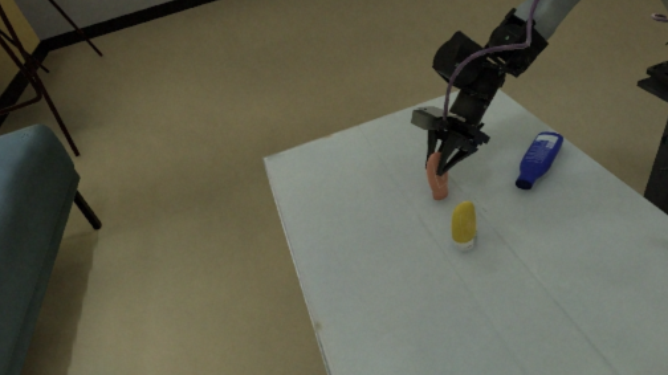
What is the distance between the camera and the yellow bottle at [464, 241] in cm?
74.7 cm
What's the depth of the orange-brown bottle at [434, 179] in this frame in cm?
82.8 cm
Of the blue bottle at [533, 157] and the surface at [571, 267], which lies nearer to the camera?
the surface at [571, 267]
